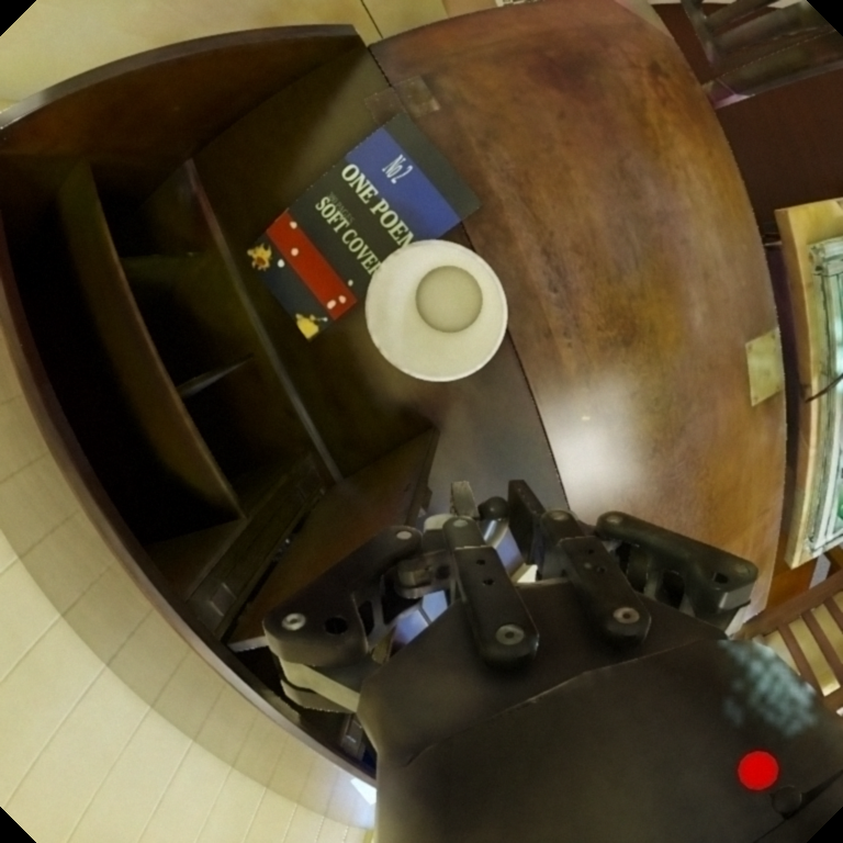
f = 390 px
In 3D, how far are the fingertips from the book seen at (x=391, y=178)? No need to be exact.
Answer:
26cm
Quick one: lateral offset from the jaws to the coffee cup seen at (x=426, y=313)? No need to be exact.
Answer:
Left by 2cm
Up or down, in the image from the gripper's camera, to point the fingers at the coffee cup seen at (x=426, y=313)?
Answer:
Up
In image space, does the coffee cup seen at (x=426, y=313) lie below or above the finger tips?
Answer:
Above
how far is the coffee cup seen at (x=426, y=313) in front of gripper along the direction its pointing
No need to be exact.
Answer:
19cm
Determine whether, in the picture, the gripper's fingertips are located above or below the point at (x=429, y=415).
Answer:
Below
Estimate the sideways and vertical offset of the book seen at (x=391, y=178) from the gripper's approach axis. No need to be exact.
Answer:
Left by 5cm, up by 21cm
